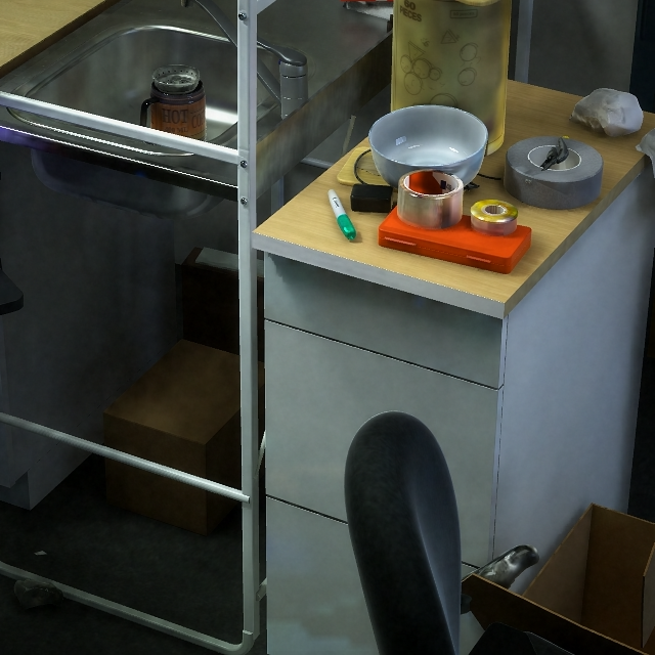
**What depth does the camera see the tap lever handle at (282,55) at in m?**
The camera is separated from the tap lever handle at (282,55) by 3.27 meters.

**How far is the tap lever handle at (282,55) from the spot at pixel (189,33) in m?**
Straight-line distance, the tap lever handle at (282,55) to the spot at pixel (189,33): 0.38 meters.

**Are the camera and the bowl at (422,135) separated by more than 1 meter? True or false?**
true

**Who's farther from the camera here, the black adapter at (370,195) or the spot at pixel (79,203)?**
For the black adapter at (370,195) versus the spot at pixel (79,203), the deeper object is the spot at pixel (79,203).

**How far from the camera would you say the spot at pixel (418,17) is in m?**
The distance from the camera to the spot at pixel (418,17) comes out to 3.08 meters.

**Estimate depth: the spot at pixel (325,210). [m]**
The estimated depth of the spot at pixel (325,210) from the camera is 3.05 meters.

